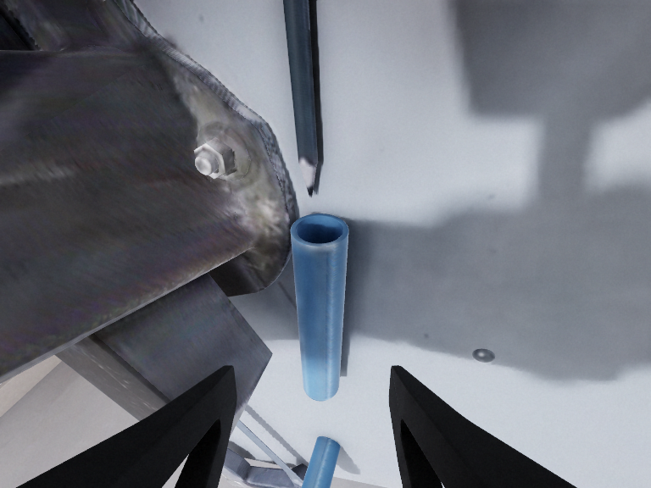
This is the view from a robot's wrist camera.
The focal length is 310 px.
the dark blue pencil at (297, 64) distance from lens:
3.5 inches
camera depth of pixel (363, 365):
7.2 inches
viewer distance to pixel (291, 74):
3.6 inches
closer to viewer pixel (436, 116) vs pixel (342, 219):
pixel (436, 116)
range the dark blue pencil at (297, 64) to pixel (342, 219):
2.2 inches
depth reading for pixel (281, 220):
4.9 inches
